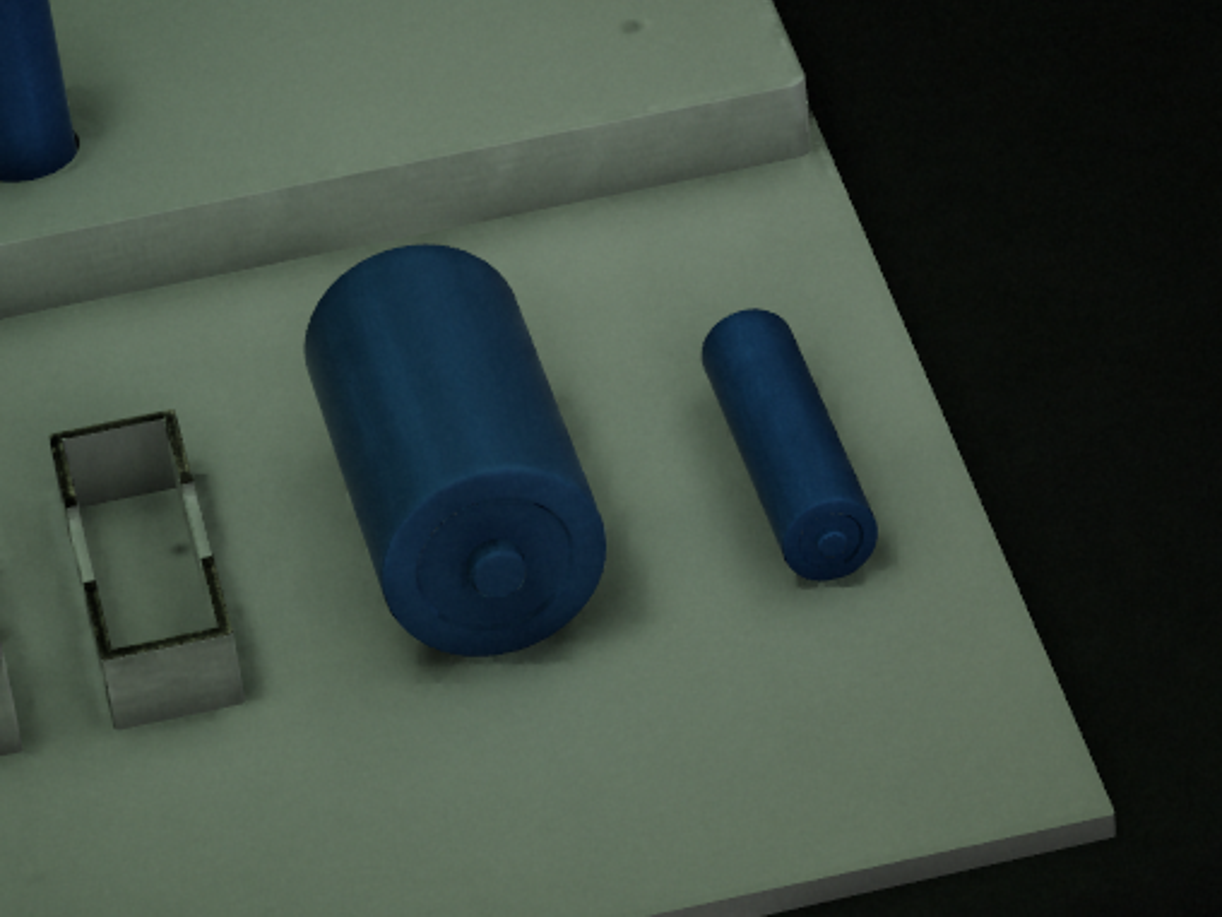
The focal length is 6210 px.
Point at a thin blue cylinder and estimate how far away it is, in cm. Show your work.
Location: (766, 405)
Edge pixels: (743, 464), (834, 425)
Size in the image = √((834 − 743)² + (464 − 425)²) = 99 px
Actual size ≈ 1.4 cm
Distance = focal length × actual size ÷ size in the image = 6210 × 1.4 ÷ 99 = 87.8 cm
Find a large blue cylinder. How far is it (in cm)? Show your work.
Location: (467, 371)
Edge pixels: (346, 486), (559, 413)
Size in the image = √((559 − 346)² + (486 − 413)²) = 225 px
Actual size ≈ 3.2 cm
Distance = focal length × actual size ÷ size in the image = 6210 × 3.2 ÷ 225 = 88.3 cm
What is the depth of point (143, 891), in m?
0.844
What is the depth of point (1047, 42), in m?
1.002
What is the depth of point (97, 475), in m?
0.911
